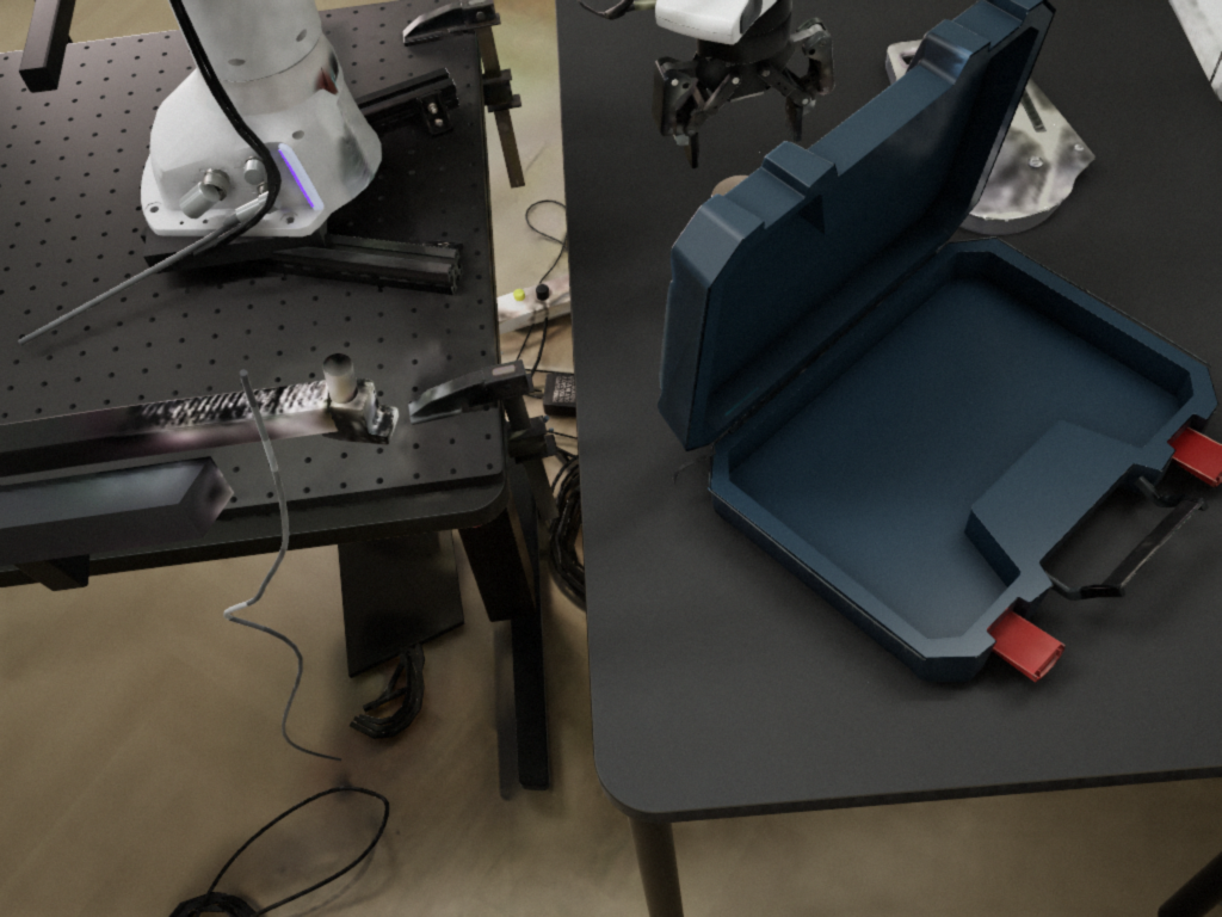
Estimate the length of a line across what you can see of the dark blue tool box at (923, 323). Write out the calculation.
Real size ≈ 42.5 cm
Endpoints: (784, 140), (1122, 586)
Size in the image = √((1122 - 784)² + (586 - 140)²) = 560 px
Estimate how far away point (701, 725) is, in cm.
95.8
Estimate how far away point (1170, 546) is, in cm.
101.1
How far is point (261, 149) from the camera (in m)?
1.037
